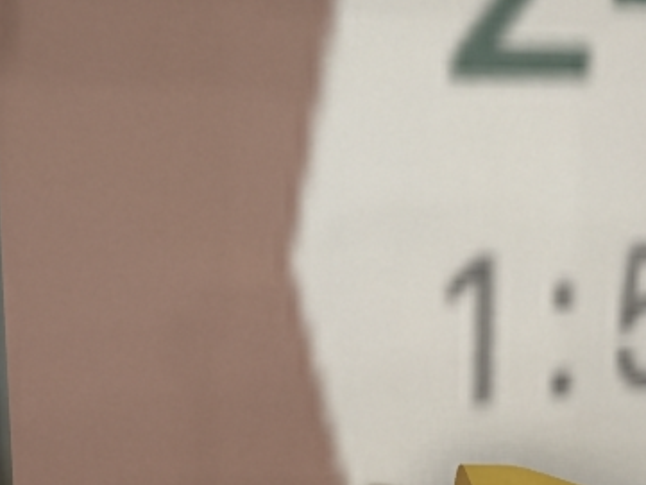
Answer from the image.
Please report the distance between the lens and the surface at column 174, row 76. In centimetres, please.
8.8 cm
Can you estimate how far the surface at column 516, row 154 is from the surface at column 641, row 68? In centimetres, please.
1.5 cm
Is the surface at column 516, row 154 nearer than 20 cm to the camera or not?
Yes
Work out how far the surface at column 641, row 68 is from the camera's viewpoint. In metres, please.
0.104 m
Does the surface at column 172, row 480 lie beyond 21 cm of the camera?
No
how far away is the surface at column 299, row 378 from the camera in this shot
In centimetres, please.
9.4 cm
